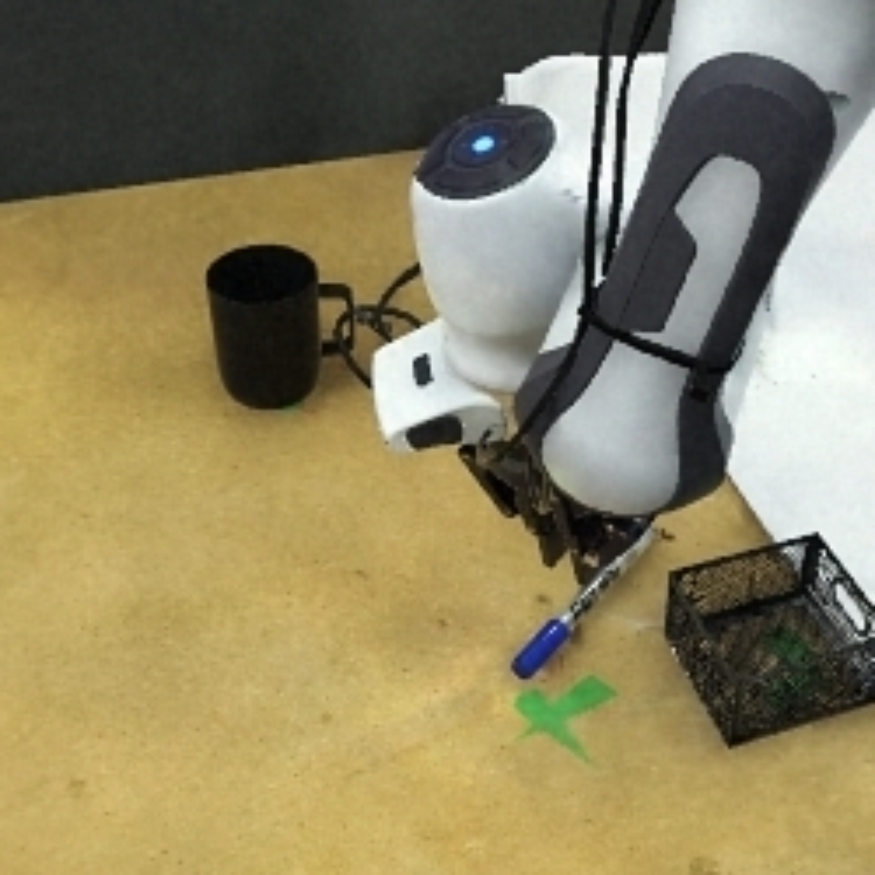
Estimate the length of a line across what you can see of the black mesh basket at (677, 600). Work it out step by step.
Actual size ≈ 11.6 cm
Opposite edges: (753, 549), (807, 724)
Apparent size = √((807 - 753)² + (724 - 549)²) = 183 px
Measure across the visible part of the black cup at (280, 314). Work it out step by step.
Actual size ≈ 12.6 cm
Opposite edges: (280, 245), (280, 409)
Apparent size = 409 - 245 = 164 px
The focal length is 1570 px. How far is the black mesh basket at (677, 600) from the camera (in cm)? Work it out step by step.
Distance = focal length × actual size / apparent size = 1570 × 11.6 / 183 = 99.5 cm
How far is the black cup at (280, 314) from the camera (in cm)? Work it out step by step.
Distance = focal length × actual size / apparent size = 1570 × 12.6 / 164 = 120.6 cm
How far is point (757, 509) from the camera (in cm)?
112.5
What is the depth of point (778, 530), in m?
1.108
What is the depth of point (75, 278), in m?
1.344
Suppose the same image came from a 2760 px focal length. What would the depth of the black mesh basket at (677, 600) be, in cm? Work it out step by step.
Distance = focal length × actual size / apparent size = 2760 × 11.6 / 183 = 175.0 cm
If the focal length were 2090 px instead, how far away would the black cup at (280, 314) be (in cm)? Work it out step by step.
Distance = focal length × actual size / apparent size = 2090 × 12.6 / 164 = 160.6 cm
